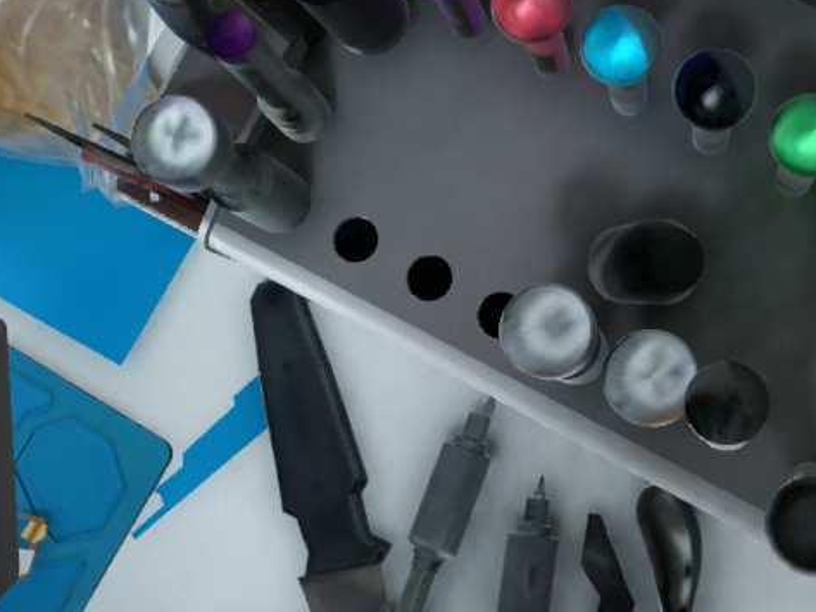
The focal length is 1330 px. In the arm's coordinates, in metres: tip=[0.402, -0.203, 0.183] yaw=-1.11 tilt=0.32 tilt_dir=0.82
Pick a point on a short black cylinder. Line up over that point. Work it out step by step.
Short black cylinder: at (652, 249)
Spot straight below the gripper: (623, 430)
Error right in the picture ≈ 0.007 m
Error up in the picture ≈ 0.038 m
Picture right, in the arm's axes = (cos(yaw), sin(yaw)) = (cos(-1.11), sin(-1.11)) = (0.445, -0.896)
Picture up, in the arm's axes = (-sin(yaw), cos(yaw)) = (0.896, 0.445)
Move = error right · picture right + error up · picture up = 0.007 · (0.445, -0.896) + 0.038 · (0.896, 0.445) = (0.037, 0.011) m
New position = tip + move = (0.402, -0.203) + (0.037, 0.011) = (0.439, -0.192) m
Length of the move = √(0.037² + 0.011²) = 0.039 m
Lined up to begin with (within 0.02 m)? 0.039 ≥ 0.02, so no
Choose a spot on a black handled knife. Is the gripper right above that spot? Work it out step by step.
Black handled knife: at (295, 395)
Spot straight below the gripper: (623, 430)
Error right in the picture ≈ -0.103 m
Error up in the picture ≈ 0.009 m
Picture right, in the arm's axes = (cos(yaw), sin(yaw)) = (cos(-1.11), sin(-1.11)) = (0.445, -0.896)
Picture up, in the arm's axes = (-sin(yaw), cos(yaw)) = (0.896, 0.445)
Move = error right · picture right + error up · picture up = -0.103 · (0.445, -0.896) + 0.009 · (0.896, 0.445) = (-0.038, 0.096) m
New position = tip + move = (0.402, -0.203) + (-0.038, 0.096) = (0.364, -0.107) m
Length of the move = √((-0.038)² + 0.096²) = 0.103 m
Lined up (within 0.02 m)? 0.103 ≥ 0.02, so no
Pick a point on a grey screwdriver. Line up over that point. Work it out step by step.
Grey screwdriver: at (459, 455)
Spot straight below the gripper: (623, 430)
Error right in the picture ≈ -0.050 m
Error up in the picture ≈ -0.009 m
Picture right, in the arm's axes = (cos(yaw), sin(yaw)) = (cos(-1.11), sin(-1.11)) = (0.445, -0.896)
Picture up, in the arm's axes = (-sin(yaw), cos(yaw)) = (0.896, 0.445)
Move = error right · picture right + error up · picture up = -0.050 · (0.445, -0.896) + (-0.009) · (0.896, 0.445) = (-0.030, 0.041) m
New position = tip + move = (0.402, -0.203) + (-0.030, 0.041) = (0.372, -0.162) m
Length of the move = √((-0.030)² + 0.041²) = 0.051 m
Lined up to begin with (within 0.02 m)? 0.051 ≥ 0.02, so no
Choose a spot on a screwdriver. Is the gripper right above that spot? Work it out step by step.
Screwdriver: at (721, 104)
Spot straight below the gripper: (623, 430)
Error right in the picture ≈ 0.021 m
Error up in the picture ≈ 0.064 m
Picture right, in the arm's axes = (cos(yaw), sin(yaw)) = (cos(-1.11), sin(-1.11)) = (0.445, -0.896)
Picture up, in the arm's axes = (-sin(yaw), cos(yaw)) = (0.896, 0.445)
Move = error right · picture right + error up · picture up = 0.021 · (0.445, -0.896) + 0.064 · (0.896, 0.445) = (0.067, 0.010) m
New position = tip + move = (0.402, -0.203) + (0.067, 0.010) = (0.469, -0.193) m
Length of the move = √(0.067² + 0.010²) = 0.068 m
Lined up (within 0.02 m)? 0.068 ≥ 0.02, so no
